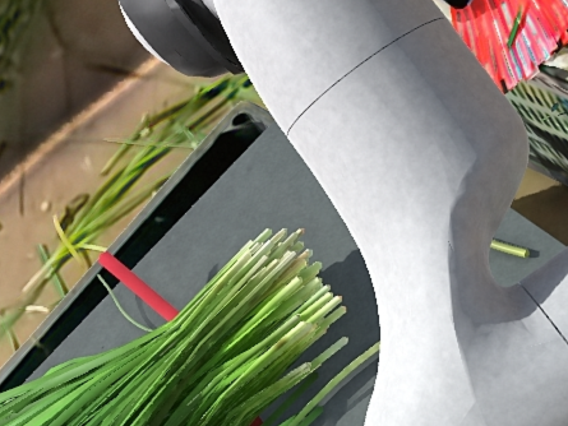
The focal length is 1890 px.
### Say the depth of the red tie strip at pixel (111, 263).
1.75 m.

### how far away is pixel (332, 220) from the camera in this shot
1.74 m.

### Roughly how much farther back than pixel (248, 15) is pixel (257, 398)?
0.59 m.

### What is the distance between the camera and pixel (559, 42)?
1.66 m.

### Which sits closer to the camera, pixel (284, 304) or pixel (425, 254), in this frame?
Pixel (425, 254).

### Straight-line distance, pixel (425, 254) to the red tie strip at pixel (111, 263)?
0.80 m.

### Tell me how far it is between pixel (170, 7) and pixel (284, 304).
0.59 m.

